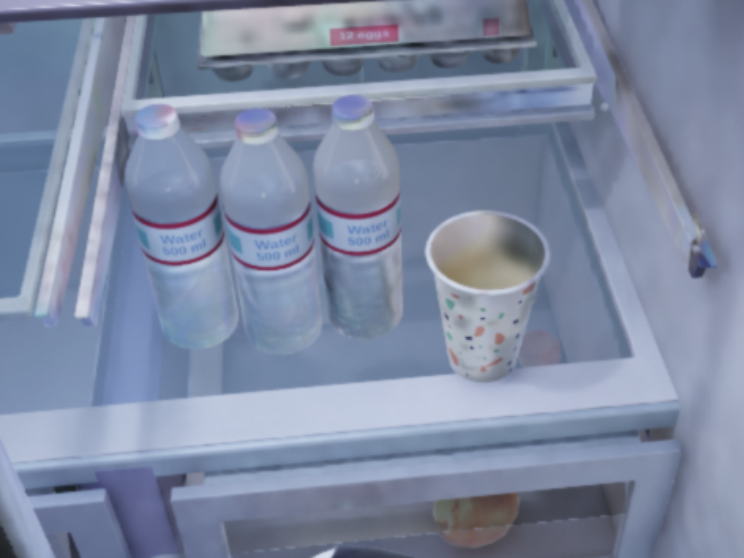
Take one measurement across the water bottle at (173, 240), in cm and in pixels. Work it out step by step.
Actual span ~ 6.2 cm
Edge pixels: (140, 247), (223, 231)
Span in pixels = sqrt((223 - 140)**2 + (247 - 231)**2) = 85 px
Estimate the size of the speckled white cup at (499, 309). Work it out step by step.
Actual span ~ 12.5 cm
Edge pixels: (478, 210), (513, 368)
Span in pixels = sqrt((513 - 478)**2 + (368 - 210)**2) = 162 px
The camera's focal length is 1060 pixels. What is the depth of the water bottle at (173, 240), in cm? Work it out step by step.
Depth = focal length * actual span / span in pixels = 1060 * 6.2 / 85 = 77.3 cm
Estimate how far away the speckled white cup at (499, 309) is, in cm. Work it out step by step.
Depth = focal length * actual span / span in pixels = 1060 * 12.5 / 162 = 81.8 cm
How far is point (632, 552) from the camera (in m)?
0.903
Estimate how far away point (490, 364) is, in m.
0.797
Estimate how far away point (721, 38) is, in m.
0.662
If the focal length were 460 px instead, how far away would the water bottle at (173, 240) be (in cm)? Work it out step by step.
Depth = focal length * actual span / span in pixels = 460 * 6.2 / 85 = 33.6 cm
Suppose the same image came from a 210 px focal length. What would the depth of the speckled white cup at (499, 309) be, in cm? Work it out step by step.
Depth = focal length * actual span / span in pixels = 210 * 12.5 / 162 = 16.2 cm
